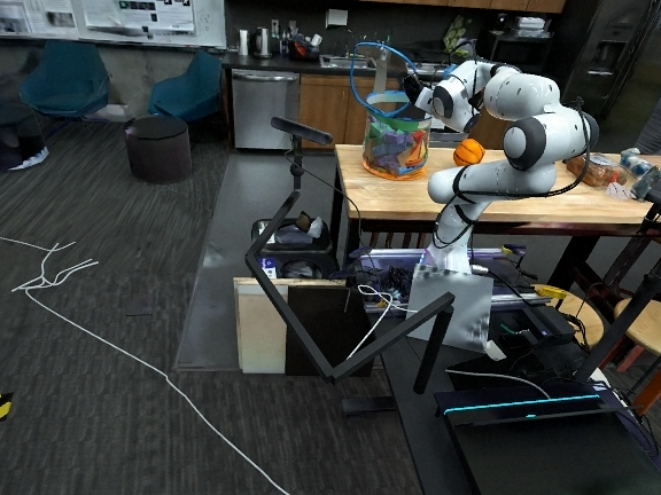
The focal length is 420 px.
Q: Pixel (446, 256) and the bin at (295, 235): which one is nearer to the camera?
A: Pixel (446, 256)
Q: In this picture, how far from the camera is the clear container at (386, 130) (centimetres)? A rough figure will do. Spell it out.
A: One hundred sixty-eight centimetres
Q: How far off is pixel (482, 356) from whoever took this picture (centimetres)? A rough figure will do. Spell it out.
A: One hundred nineteen centimetres
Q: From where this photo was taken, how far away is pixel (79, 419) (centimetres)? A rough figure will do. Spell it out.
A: One hundred eighty centimetres
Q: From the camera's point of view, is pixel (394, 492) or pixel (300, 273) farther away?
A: Pixel (300, 273)
